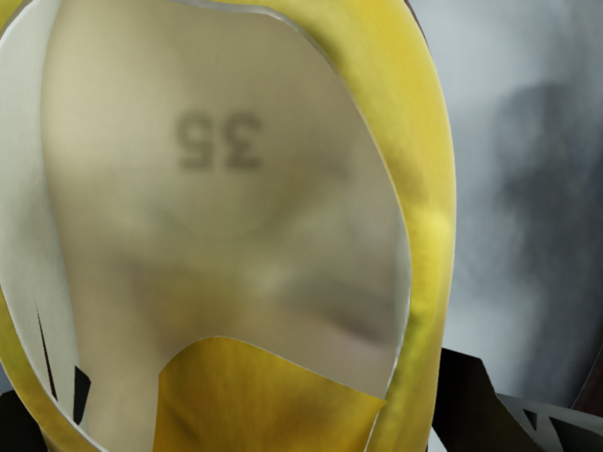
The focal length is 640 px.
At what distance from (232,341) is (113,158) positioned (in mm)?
40

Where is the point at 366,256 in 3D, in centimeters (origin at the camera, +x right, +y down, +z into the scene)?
(1.1, 0.5, 11.3)

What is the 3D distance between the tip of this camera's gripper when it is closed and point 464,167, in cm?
6.4

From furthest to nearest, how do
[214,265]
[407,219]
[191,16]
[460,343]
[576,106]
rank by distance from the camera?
[460,343], [576,106], [214,265], [191,16], [407,219]

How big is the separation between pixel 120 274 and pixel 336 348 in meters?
0.042

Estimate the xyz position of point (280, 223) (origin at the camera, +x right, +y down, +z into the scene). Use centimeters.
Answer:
(-0.4, 0.0, 10.9)

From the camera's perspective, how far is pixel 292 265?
0.113 meters

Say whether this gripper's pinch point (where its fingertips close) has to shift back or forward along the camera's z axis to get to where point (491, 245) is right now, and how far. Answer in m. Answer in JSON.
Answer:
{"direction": "forward", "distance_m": 0.022}

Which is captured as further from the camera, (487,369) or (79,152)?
(487,369)

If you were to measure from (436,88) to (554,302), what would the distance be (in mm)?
107

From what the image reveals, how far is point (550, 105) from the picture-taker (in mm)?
133

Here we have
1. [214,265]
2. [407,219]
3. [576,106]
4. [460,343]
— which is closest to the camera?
[407,219]

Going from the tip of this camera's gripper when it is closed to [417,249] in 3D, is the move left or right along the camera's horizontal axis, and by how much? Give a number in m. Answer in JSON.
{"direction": "right", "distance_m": 0.023}

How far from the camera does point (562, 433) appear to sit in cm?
9.4

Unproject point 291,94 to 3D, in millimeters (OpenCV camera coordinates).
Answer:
(-2, -20, 98)

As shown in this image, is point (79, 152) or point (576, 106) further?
point (576, 106)

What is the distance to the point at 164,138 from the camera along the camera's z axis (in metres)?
0.101

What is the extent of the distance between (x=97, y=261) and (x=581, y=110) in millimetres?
101

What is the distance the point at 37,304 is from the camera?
97 millimetres

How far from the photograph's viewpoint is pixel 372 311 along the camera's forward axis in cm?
11.9

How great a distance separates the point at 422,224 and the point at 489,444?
5.3 centimetres

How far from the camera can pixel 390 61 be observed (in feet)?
0.180

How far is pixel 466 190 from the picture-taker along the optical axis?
141 mm

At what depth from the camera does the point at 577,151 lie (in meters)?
0.138

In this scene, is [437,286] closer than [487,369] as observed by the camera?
Yes

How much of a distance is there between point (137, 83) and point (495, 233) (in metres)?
0.088

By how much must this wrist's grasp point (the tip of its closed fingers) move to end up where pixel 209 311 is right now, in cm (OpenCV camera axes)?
(-0.5, -1.4, -0.9)
